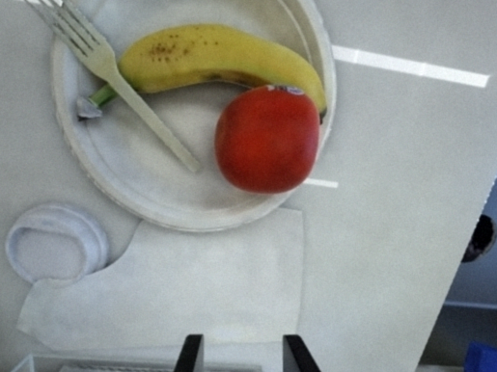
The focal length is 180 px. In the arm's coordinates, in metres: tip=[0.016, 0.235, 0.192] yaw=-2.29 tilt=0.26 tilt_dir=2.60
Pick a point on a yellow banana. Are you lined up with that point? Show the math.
Yellow banana: pixel (258, 67)
Spot straight below the gripper: (229, 241)
Gap right in the picture ≈ 0.019 m
Gap up in the picture ≈ 0.148 m
Picture right, in the arm's axes = (cos(yaw), sin(yaw)) = (cos(-2.29), sin(-2.29)) = (-0.659, -0.752)
Picture up, in the arm's axes = (-sin(yaw), cos(yaw)) = (0.752, -0.659)
Move = gap right × picture right + gap up × picture up = 0.019 × (-0.659, -0.752) + 0.148 × (0.752, -0.659) = (0.099, -0.112) m
Goal = tip + move = (0.016, 0.235) + (0.099, -0.112) = (0.115, 0.123) m
Length of the move = √(0.099² + (-0.112)²) = 0.149 m
Lined up (within 0.02 m)? 0.149 ≥ 0.02, so no
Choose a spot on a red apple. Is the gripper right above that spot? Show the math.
Red apple: pixel (269, 146)
Spot straight below the gripper: (229, 241)
Gap right in the picture ≈ 0.020 m
Gap up in the picture ≈ 0.089 m
Picture right, in the arm's axes = (cos(yaw), sin(yaw)) = (cos(-2.29), sin(-2.29)) = (-0.659, -0.752)
Picture up, in the arm's axes = (-sin(yaw), cos(yaw)) = (0.752, -0.659)
Move = gap right × picture right + gap up × picture up = 0.020 × (-0.659, -0.752) + 0.089 × (0.752, -0.659) = (0.054, -0.074) m
Goal = tip + move = (0.016, 0.235) + (0.054, -0.074) = (0.070, 0.161) m
Length of the move = √(0.054² + (-0.074)²) = 0.092 m
Lined up (within 0.02 m)? 0.092 ≥ 0.02, so no
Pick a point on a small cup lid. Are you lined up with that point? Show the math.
Small cup lid: pixel (82, 243)
Spot straight below the gripper: (229, 241)
Gap right in the picture ≈ -0.138 m
Gap up in the picture ≈ 0.009 m
Picture right, in the arm's axes = (cos(yaw), sin(yaw)) = (cos(-2.29), sin(-2.29)) = (-0.659, -0.752)
Picture up, in the arm's axes = (-sin(yaw), cos(yaw)) = (0.752, -0.659)
Move = gap right × picture right + gap up × picture up = -0.138 × (-0.659, -0.752) + 0.009 × (0.752, -0.659) = (0.098, 0.098) m
Goal = tip + move = (0.016, 0.235) + (0.098, 0.098) = (0.114, 0.333) m
Length of the move = √(0.098² + 0.098²) = 0.139 m
Lined up (within 0.02 m)? 0.139 ≥ 0.02, so no
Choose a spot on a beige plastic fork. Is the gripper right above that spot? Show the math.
Beige plastic fork: pixel (101, 62)
Spot straight below the gripper: (229, 241)
Gap right in the picture ≈ -0.098 m
Gap up in the picture ≈ 0.157 m
Picture right, in the arm's axes = (cos(yaw), sin(yaw)) = (cos(-2.29), sin(-2.29)) = (-0.659, -0.752)
Picture up, in the arm's axes = (-sin(yaw), cos(yaw)) = (0.752, -0.659)
Move = gap right × picture right + gap up × picture up = -0.098 × (-0.659, -0.752) + 0.157 × (0.752, -0.659) = (0.183, -0.030) m
Goal = tip + move = (0.016, 0.235) + (0.183, -0.030) = (0.199, 0.205) m
Length of the move = √(0.183² + (-0.030)²) = 0.185 m
Lined up (within 0.02 m)? 0.185 ≥ 0.02, so no
